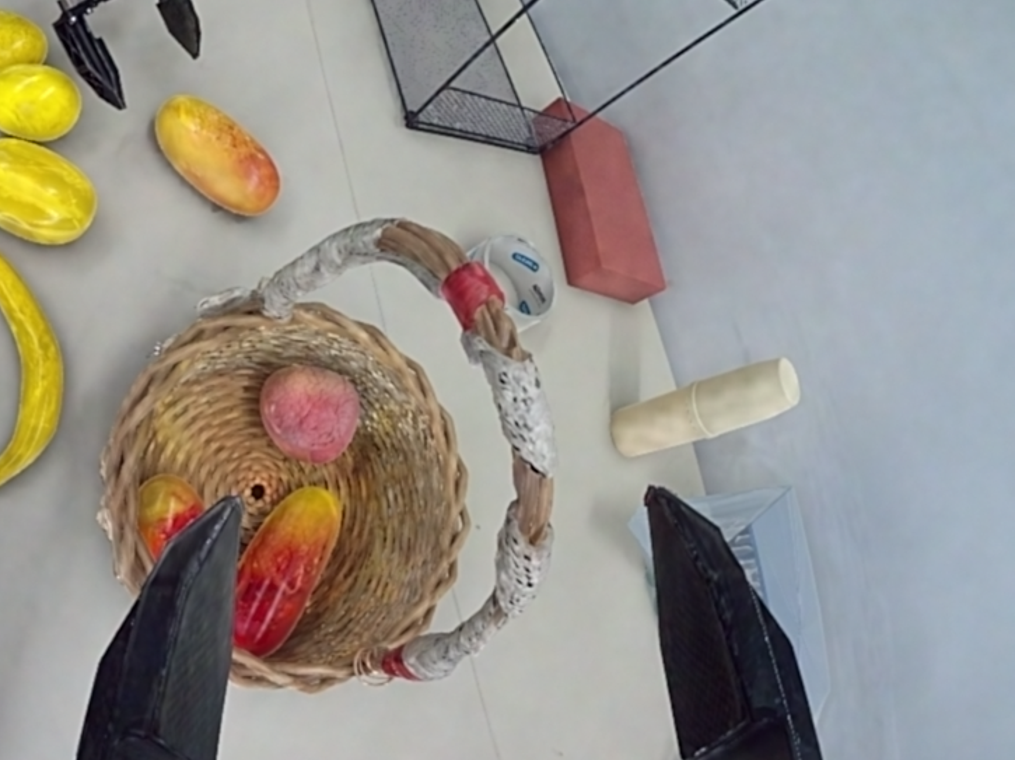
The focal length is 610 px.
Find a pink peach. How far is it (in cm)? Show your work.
Pixel: (324, 409)
Opposite edges: (261, 414), (358, 414)
Apparent size = 358 - 261 = 97 px
Actual size ≈ 5.8 cm
Depth = focal length × actual size / apparent size = 610 × 5.8 / 97 = 36.5 cm
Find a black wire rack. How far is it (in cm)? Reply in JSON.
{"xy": [459, 84], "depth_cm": 63.8}
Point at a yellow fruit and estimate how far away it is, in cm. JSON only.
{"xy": [14, 188], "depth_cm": 29.8}
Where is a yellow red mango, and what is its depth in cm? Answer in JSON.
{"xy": [181, 125], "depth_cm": 38.1}
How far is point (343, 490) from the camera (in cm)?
39.7
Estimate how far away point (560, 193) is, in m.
0.65
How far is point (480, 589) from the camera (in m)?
0.45
